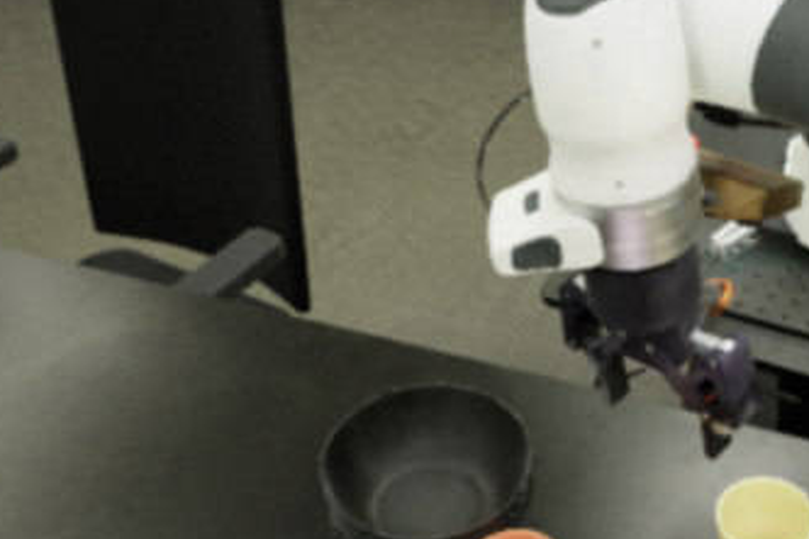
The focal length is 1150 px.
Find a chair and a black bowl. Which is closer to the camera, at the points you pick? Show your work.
Chair: pixel (147, 3), depth ≈ 160.4 cm
Black bowl: pixel (456, 437), depth ≈ 100.9 cm
Compare the depths: 100.9 < 160.4
Closer to the camera: black bowl
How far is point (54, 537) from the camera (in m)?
1.009
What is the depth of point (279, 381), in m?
1.158
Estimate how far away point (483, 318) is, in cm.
235.9
